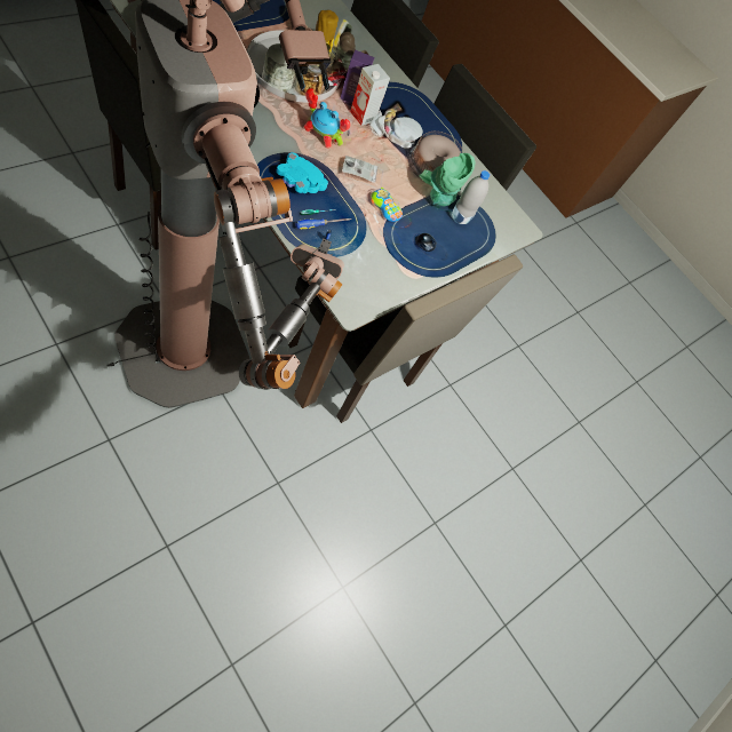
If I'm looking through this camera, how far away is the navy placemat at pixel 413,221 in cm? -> Approximately 217 centimeters.
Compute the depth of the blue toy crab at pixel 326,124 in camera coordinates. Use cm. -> The camera is 216 centimeters from the blue toy crab at pixel 326,124.
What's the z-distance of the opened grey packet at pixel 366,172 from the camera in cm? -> Close to 218 centimeters.
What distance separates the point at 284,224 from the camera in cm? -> I'd estimate 201 centimeters.
